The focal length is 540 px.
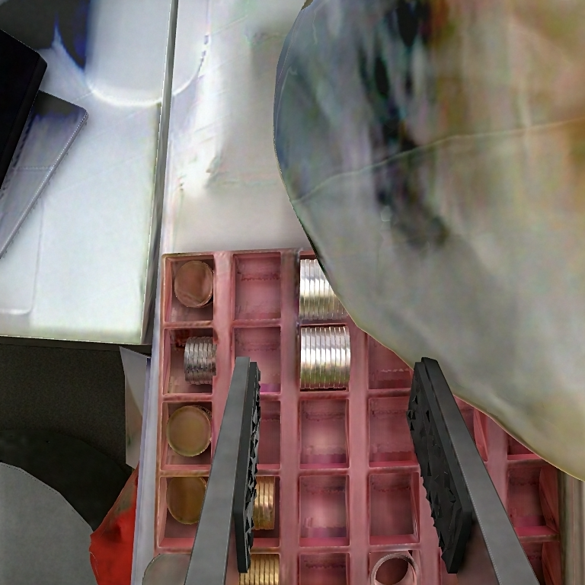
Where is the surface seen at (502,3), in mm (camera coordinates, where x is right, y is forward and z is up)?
(66, 170, 90)

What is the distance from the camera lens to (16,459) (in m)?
0.783

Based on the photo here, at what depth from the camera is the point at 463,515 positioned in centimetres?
11.3

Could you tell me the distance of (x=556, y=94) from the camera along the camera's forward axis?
0.153m

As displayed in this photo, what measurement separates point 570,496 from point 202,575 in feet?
0.541

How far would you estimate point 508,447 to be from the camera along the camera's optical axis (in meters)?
0.221

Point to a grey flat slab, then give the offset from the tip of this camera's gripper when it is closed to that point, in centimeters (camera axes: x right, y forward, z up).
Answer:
[52, 115], offset (-12.2, 8.5, 11.0)

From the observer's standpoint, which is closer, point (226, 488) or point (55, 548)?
point (226, 488)

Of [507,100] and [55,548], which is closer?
[507,100]

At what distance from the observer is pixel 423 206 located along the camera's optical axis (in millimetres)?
154

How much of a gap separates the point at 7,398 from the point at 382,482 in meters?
0.991

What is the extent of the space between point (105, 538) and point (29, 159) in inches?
15.34

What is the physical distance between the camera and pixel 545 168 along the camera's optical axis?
0.146 m

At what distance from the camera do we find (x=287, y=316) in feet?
0.703

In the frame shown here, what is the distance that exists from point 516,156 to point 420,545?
0.144 m

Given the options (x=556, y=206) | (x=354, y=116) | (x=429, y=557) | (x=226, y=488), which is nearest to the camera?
(x=226, y=488)

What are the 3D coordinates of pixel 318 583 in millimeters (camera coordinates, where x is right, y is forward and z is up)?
(11, 219, -117)

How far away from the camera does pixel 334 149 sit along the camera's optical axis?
165 millimetres
